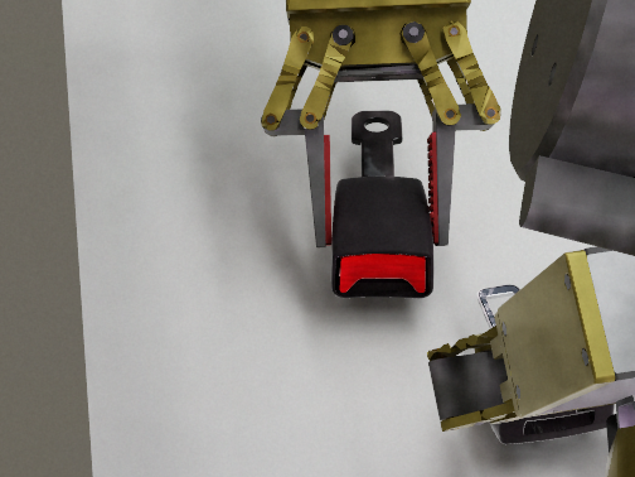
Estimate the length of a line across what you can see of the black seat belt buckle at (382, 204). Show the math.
Actual size ≈ 4.7 cm
Edge pixels: (334, 204), (428, 204)
Size in pixels = 428 − 334 = 94 px
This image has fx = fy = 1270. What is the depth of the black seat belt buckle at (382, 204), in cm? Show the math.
Depth = focal length × actual size / size in pixels = 1270 × 4.7 / 94 = 63.5 cm
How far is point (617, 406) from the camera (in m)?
0.445
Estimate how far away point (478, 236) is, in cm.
69.6
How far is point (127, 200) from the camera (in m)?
0.754
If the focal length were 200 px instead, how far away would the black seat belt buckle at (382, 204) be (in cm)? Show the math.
Depth = focal length × actual size / size in pixels = 200 × 4.7 / 94 = 10.0 cm
